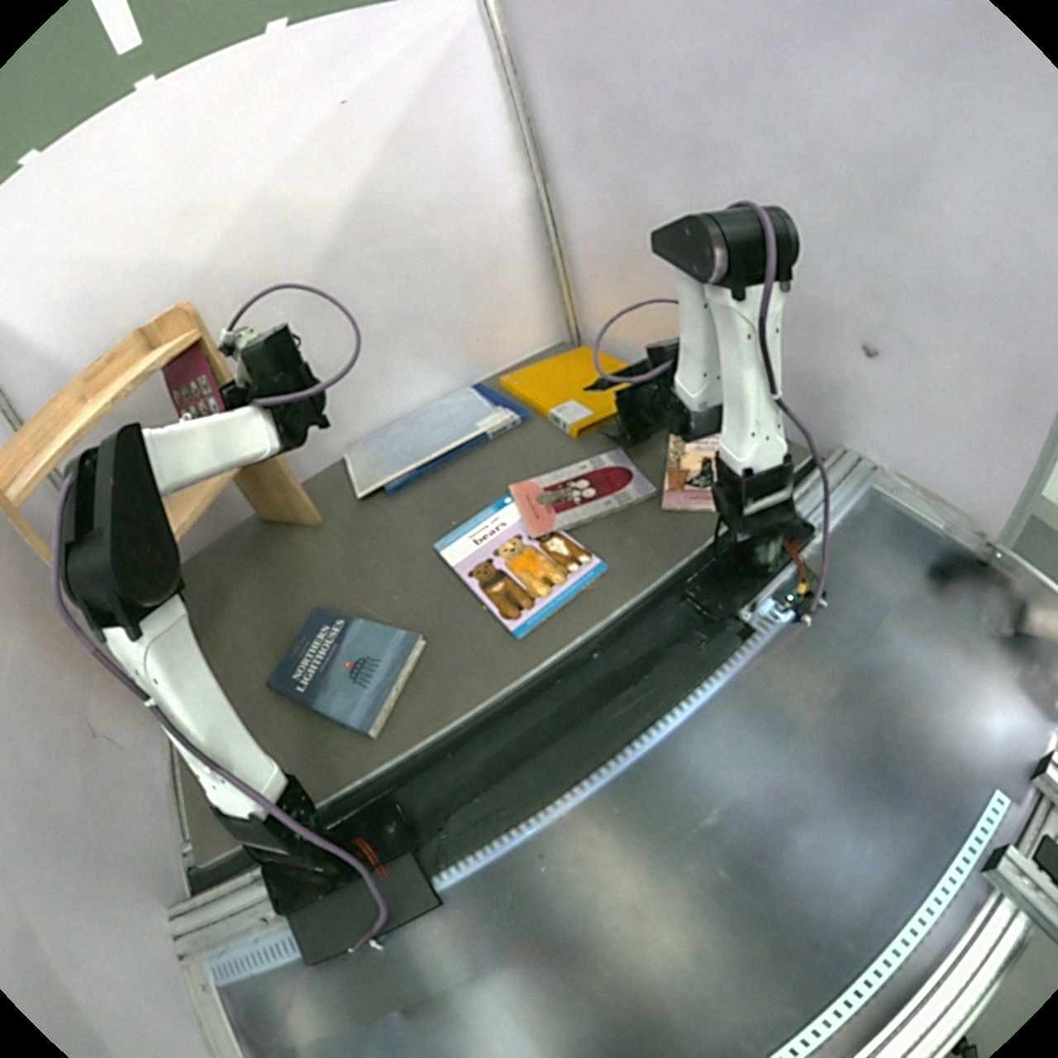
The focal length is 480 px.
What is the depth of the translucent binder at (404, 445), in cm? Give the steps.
True span ≈ 33.0 cm
Endpoints: (349, 474), (490, 400)
Span in the image = √((490 - 349)² + (474 - 400)²) = 159 px
Depth = focal length × true span / span in the image = 480 × 33.0 / 159 = 99.6 cm
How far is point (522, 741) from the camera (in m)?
0.49
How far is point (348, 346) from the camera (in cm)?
91.3
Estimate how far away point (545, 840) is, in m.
0.41
